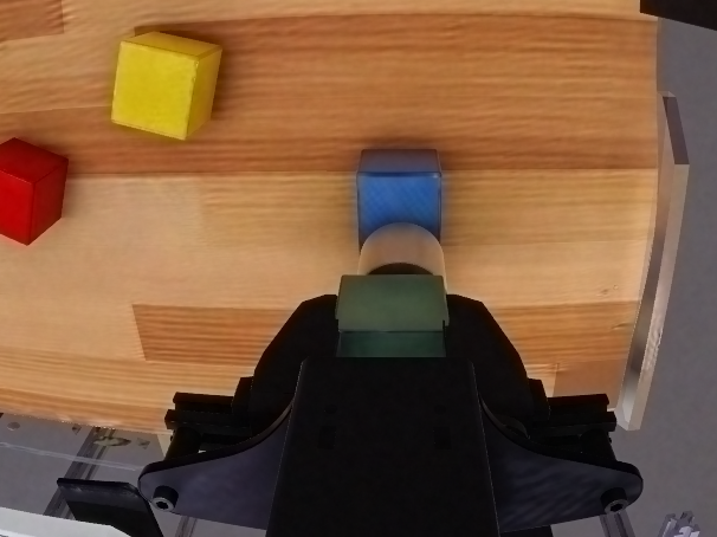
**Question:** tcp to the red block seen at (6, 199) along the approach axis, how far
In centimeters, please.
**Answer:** I'd say 4.5 centimeters.

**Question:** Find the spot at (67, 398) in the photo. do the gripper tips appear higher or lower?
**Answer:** The gripper tips are higher in the photo.

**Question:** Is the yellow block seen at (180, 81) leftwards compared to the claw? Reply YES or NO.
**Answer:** YES.

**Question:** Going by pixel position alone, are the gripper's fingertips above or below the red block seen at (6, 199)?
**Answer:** In the frame, the gripper's fingertips are below the red block seen at (6, 199).

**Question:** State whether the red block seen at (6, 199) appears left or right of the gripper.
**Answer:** The red block seen at (6, 199)? left.

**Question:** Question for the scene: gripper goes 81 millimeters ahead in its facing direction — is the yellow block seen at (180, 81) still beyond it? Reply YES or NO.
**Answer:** NO.

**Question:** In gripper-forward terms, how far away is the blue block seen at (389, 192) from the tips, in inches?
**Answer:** Still 1.8 inches.

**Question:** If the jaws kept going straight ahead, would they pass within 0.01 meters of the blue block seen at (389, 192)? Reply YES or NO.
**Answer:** NO.

